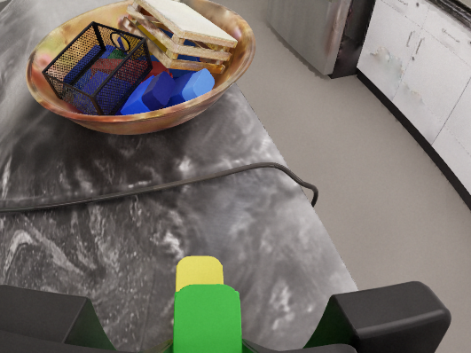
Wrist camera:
gripper lateral delta to the dark cable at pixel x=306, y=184: Right 123 millimeters
jaw tips to the dark cable forward along the gripper's axis: 244 millimeters
